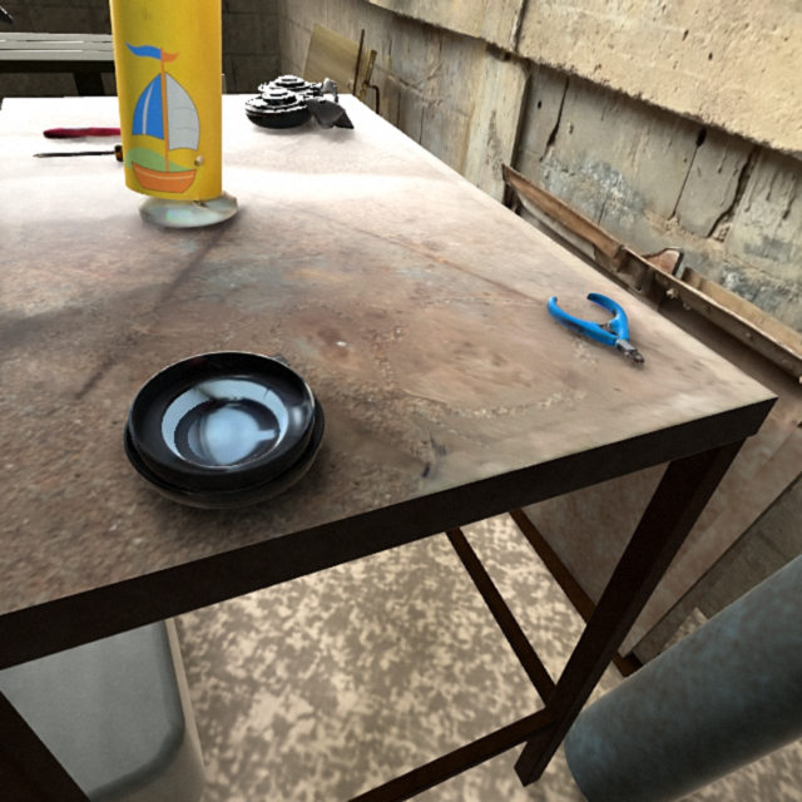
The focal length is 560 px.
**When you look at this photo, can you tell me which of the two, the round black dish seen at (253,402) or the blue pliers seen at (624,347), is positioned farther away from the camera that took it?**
blue pliers

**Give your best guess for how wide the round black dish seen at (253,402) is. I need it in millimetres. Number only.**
97

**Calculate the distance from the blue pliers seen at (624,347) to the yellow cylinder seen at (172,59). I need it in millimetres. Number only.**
451

